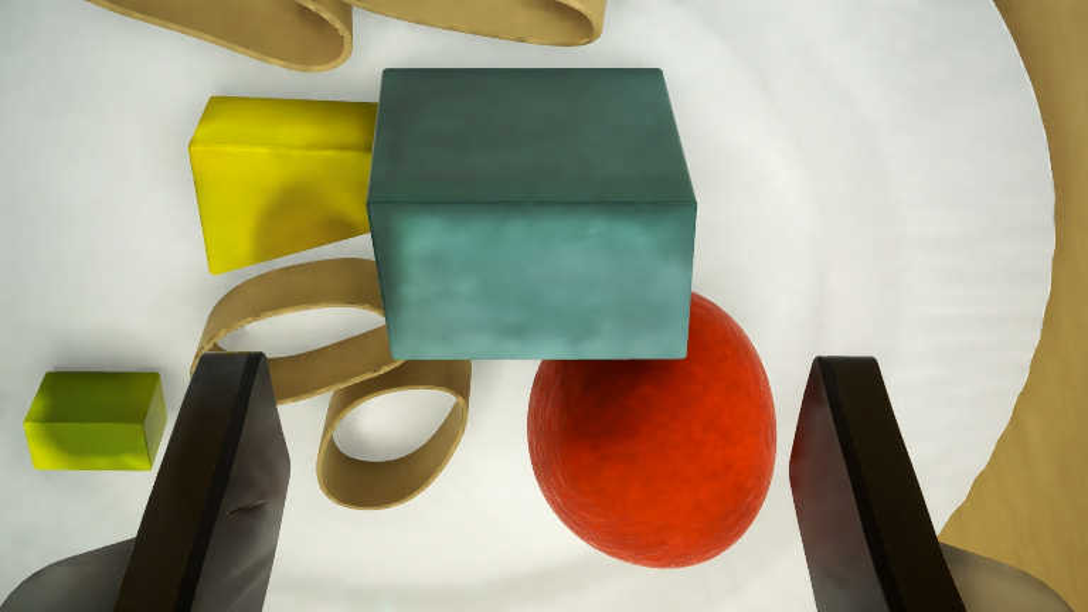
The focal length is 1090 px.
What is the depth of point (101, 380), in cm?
20.1
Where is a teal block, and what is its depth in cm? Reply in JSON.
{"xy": [581, 199], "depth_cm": 13.7}
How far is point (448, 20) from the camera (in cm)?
14.7
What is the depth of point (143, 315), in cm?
19.5
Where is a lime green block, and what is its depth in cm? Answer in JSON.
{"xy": [67, 425], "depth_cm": 19.3}
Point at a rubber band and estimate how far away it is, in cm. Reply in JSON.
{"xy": [285, 292], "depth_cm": 18.1}
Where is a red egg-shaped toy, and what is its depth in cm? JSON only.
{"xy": [656, 422], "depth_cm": 15.5}
